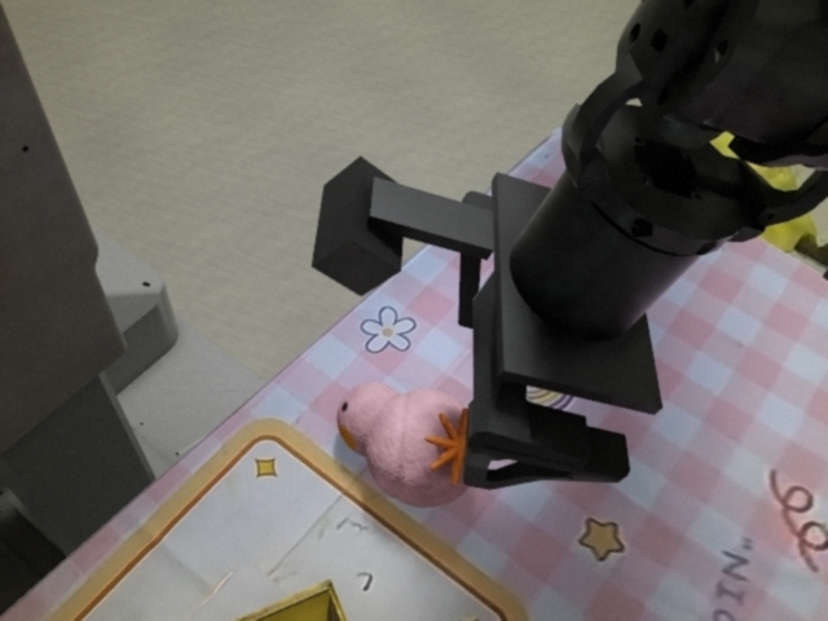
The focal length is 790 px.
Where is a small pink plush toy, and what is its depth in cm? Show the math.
Position in the image: (393, 448)
Edges: (402, 393), (402, 501)
Span in pixels = 501 - 393 = 108 px
Physical span: about 6.1 cm
Distance from the camera = focal length * physical span / span in pixels = 790 * 6.1 / 108 = 44.6 cm
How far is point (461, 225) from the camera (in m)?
0.294
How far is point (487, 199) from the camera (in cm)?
37.4
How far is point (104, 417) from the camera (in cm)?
76.2
